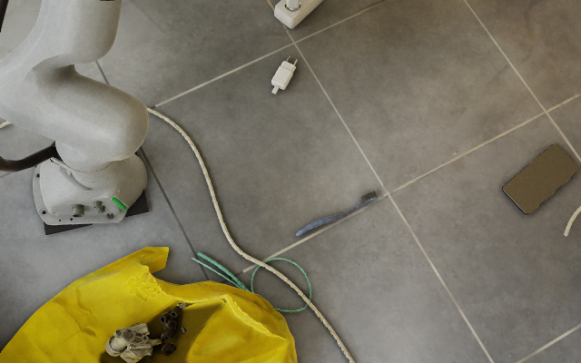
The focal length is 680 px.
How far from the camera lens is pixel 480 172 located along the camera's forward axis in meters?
1.418

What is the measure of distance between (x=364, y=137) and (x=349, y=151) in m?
0.045

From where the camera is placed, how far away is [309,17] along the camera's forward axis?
5.011ft

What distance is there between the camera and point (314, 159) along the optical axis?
1413 mm

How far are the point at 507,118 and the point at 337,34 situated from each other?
0.414m

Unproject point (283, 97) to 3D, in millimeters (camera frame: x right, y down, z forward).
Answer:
(-15, -180, 1458)

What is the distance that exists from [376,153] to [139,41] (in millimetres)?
571

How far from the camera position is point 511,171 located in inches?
56.02

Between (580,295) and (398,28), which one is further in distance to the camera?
(398,28)

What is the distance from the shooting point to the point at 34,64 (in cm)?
98.7

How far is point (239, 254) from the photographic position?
4.391 feet

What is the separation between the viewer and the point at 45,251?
4.343 feet

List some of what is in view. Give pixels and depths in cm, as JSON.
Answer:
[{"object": "off-white cord", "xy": [273, 269], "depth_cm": 131.8}, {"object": "dark smartphone", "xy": [549, 172], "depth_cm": 141.6}, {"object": "blue toothbrush", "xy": [373, 194], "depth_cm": 137.8}]

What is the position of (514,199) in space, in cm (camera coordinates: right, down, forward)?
(45.8, 3.6, 139.3)

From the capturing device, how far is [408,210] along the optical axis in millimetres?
1384

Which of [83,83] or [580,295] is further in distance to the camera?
[580,295]

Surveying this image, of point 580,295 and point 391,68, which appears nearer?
point 580,295

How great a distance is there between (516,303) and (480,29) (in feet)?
2.026
